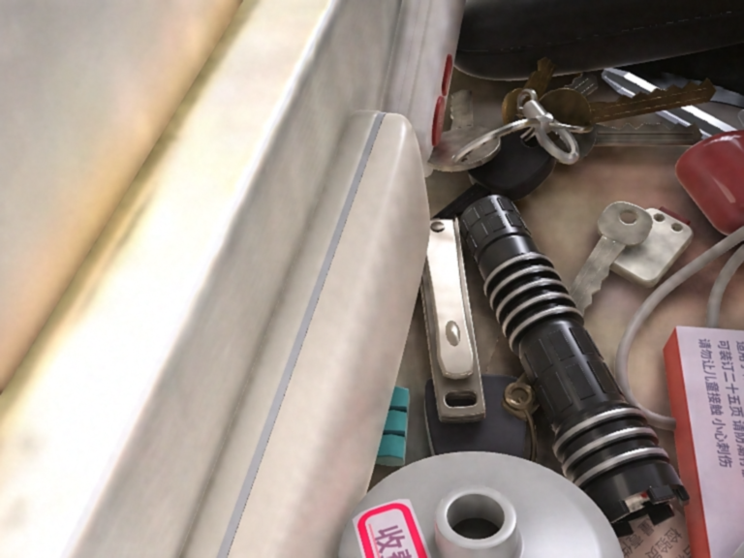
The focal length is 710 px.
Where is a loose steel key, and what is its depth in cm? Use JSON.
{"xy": [607, 248], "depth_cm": 20.8}
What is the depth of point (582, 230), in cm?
22.1
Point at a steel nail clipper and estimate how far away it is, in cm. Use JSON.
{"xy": [446, 302], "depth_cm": 19.2}
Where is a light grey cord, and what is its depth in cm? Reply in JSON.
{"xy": [636, 318], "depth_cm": 19.7}
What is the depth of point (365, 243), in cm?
15.4
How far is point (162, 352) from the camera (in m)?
0.101
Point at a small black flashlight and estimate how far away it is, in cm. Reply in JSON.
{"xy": [595, 457], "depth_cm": 15.7}
